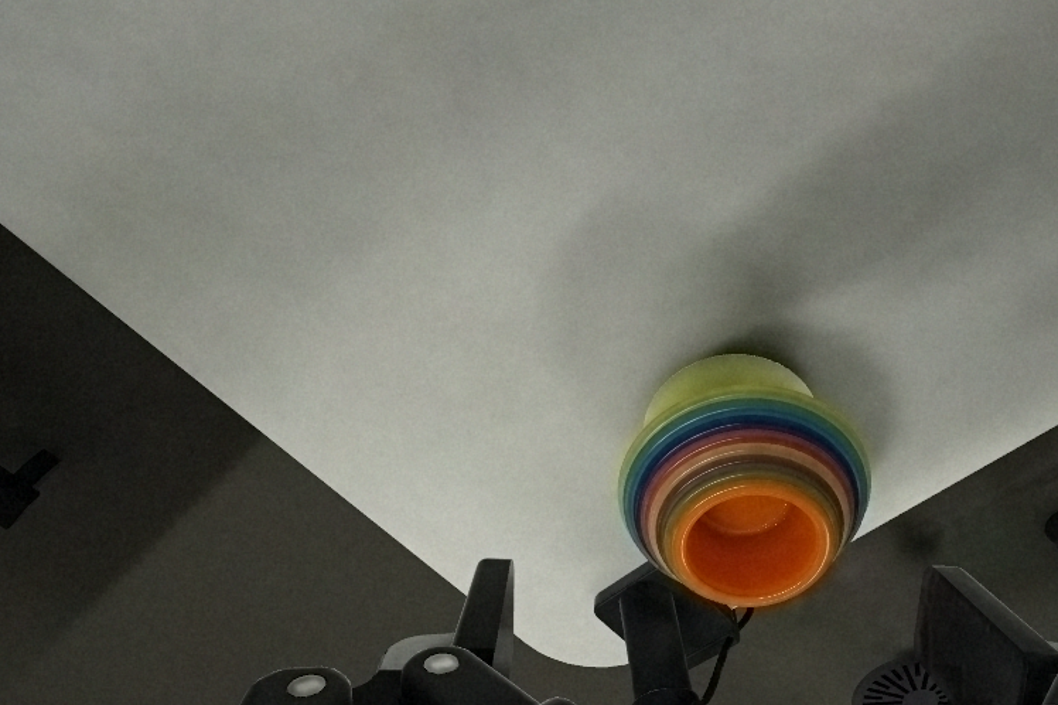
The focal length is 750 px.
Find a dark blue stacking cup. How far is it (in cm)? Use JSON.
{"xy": [690, 433], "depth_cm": 23.8}
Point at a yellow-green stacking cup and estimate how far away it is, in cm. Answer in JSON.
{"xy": [724, 377], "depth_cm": 26.3}
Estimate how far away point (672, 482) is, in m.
0.237
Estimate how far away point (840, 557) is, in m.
1.101
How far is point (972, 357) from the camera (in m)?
0.276
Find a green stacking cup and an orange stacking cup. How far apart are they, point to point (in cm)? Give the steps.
Green stacking cup: at (757, 474), depth ≈ 22.4 cm
Orange stacking cup: at (753, 532), depth ≈ 26.9 cm
Offset across the image ≈ 2.5 cm
Depth offset = 26.9 − 22.4 = 4.5 cm
Straight-line distance = √(offset across the image² + depth offset²) = √(2.5² + 4.5²) = 5.1 cm
